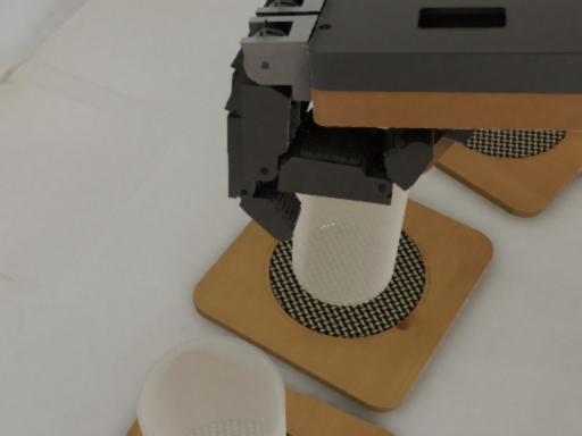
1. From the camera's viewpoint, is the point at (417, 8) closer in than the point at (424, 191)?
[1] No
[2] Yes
[2]
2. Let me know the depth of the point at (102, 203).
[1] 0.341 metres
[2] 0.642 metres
[2]
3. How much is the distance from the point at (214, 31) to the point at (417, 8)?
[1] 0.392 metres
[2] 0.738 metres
[1]
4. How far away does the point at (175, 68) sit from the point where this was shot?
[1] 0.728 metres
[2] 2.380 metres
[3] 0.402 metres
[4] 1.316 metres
[1]
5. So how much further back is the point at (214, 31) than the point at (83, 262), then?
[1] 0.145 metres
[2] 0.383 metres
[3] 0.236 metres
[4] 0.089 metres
[1]
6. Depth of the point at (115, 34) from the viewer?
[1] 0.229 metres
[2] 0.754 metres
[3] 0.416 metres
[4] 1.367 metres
[2]
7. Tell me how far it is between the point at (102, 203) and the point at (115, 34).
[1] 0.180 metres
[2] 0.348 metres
[1]
